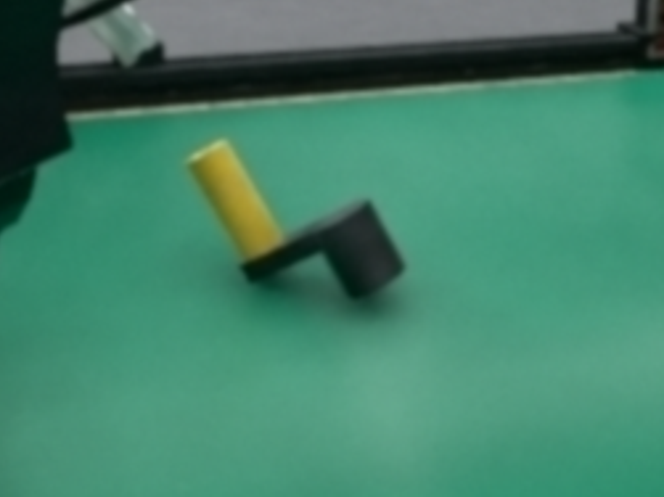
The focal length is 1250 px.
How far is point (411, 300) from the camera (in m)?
0.430
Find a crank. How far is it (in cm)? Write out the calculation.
Location: (353, 249)
Edges: (206, 200), (396, 277)
Span in the image = sqrt((396 - 206)^2 + (277 - 200)^2) = 205 px
True span ≈ 7.0 cm
Distance = focal length * true span / span in the image = 1250 * 7.0 / 205 = 42.7 cm
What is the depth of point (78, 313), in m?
0.406
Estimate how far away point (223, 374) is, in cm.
37.7
